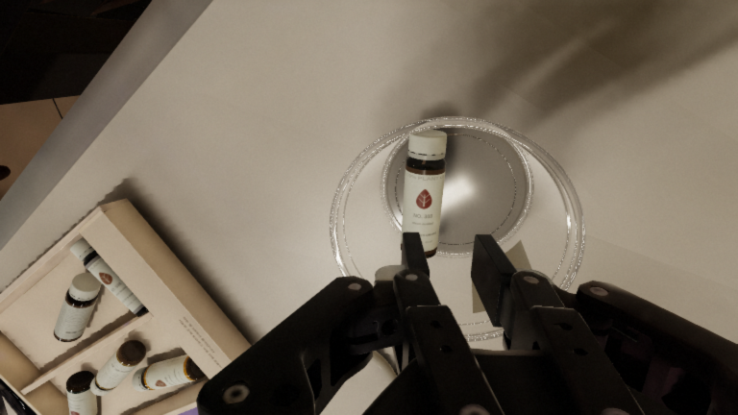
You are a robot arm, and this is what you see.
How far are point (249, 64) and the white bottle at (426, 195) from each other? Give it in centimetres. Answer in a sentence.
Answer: A string stretched from point (249, 64) to the white bottle at (426, 195) would measure 14.2 centimetres.
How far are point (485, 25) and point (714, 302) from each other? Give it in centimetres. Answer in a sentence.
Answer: A string stretched from point (485, 25) to point (714, 302) would measure 21.8 centimetres.
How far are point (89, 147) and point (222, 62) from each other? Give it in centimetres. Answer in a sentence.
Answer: A string stretched from point (89, 147) to point (222, 62) would measure 14.4 centimetres.
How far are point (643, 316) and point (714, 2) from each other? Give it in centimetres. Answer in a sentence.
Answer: A string stretched from point (643, 316) to point (714, 2) would measure 17.5 centimetres.
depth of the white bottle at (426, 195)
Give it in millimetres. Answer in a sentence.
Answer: The distance from the camera to the white bottle at (426, 195) is 225 millimetres.
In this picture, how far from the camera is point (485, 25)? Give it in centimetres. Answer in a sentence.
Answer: From where the picture was taken, point (485, 25) is about 20.9 centimetres away.
